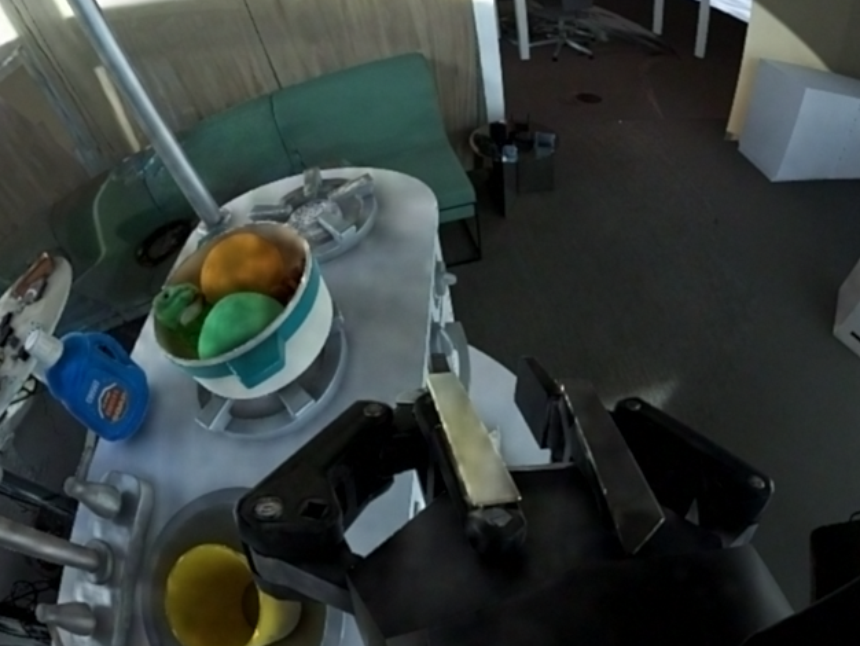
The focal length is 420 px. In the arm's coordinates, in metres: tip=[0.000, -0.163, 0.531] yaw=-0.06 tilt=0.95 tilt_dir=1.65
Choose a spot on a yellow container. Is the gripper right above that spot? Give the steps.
Yellow container: at (220, 586)
Spot straight below the gripper: (487, 536)
Error right in the image ≈ -0.196 m
Error up in the image ≈ -0.092 m
Image right, in the arm's axes = (cos(yaw), sin(yaw)) = (cos(-0.06), sin(-0.06)) = (0.998, -0.060)
Image up, in the arm's axes = (-sin(yaw), cos(yaw)) = (0.060, 0.998)
Move = error right × image right + error up × image up = -0.196 × (0.998, -0.060) + (-0.092) × (0.060, 0.998) = (-0.201, -0.080) m
New position = tip + move = (0.000, -0.163) + (-0.201, -0.080) = (-0.201, -0.243) m
Distance to move = √((-0.201)² + (-0.080)²) = 0.216 m
Lined up (within 0.02 m)? 0.216 ≥ 0.02, so no
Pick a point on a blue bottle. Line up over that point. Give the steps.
Blue bottle: at (117, 386)
Spot straight below the gripper: (487, 536)
Error right in the image ≈ -0.284 m
Error up in the image ≈ 0.047 m
Image right, in the arm's axes = (cos(yaw), sin(yaw)) = (cos(-0.06), sin(-0.06)) = (0.998, -0.060)
Image up, in the arm's axes = (-sin(yaw), cos(yaw)) = (0.060, 0.998)
Move = error right × image right + error up × image up = -0.284 × (0.998, -0.060) + 0.047 × (0.060, 0.998) = (-0.281, 0.064) m
New position = tip + move = (0.000, -0.163) + (-0.281, 0.064) = (-0.281, -0.099) m
Distance to move = √((-0.281)² + 0.064²) = 0.288 m
Lined up already (within 0.02 m)? 0.288 ≥ 0.02, so no
